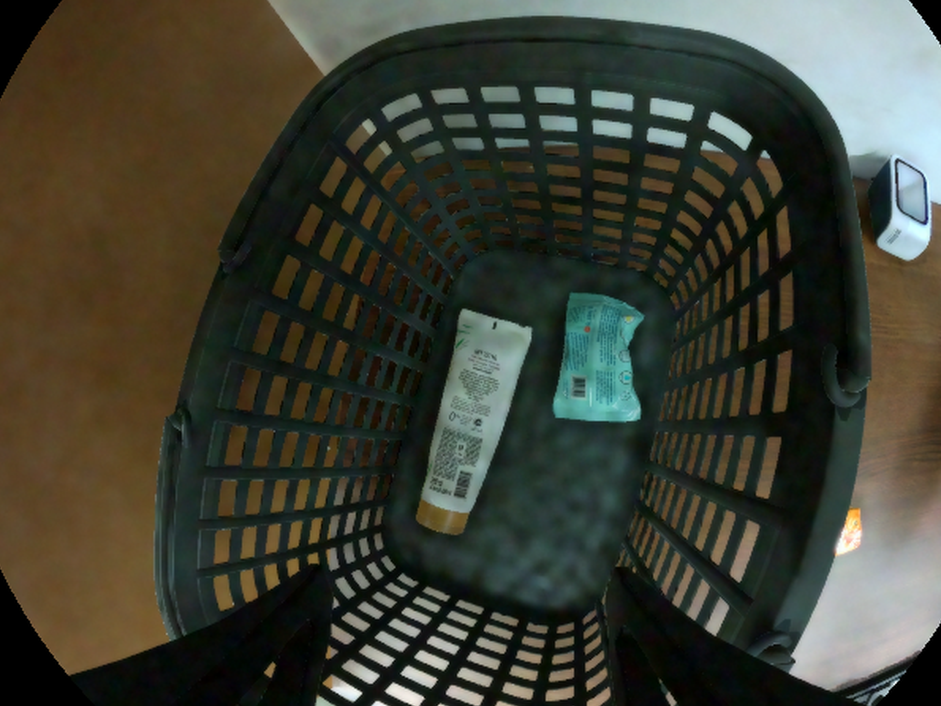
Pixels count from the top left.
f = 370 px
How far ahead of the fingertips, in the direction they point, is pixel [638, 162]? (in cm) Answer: 17.2 cm
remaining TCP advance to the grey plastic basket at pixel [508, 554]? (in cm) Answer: 20.1 cm
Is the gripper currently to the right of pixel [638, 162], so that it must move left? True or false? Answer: false
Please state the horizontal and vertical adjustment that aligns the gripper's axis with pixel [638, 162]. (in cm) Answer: 10.5 cm to the right / 14.3 cm up
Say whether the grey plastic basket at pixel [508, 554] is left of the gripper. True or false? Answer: false
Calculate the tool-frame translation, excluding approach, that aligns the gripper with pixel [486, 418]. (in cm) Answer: 0.6 cm to the right / 7.0 cm down
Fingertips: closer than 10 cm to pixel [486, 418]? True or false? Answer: false
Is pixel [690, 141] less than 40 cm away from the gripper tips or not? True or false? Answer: true
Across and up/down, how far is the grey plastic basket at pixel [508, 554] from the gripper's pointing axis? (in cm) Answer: 2.7 cm to the right / 19.8 cm down
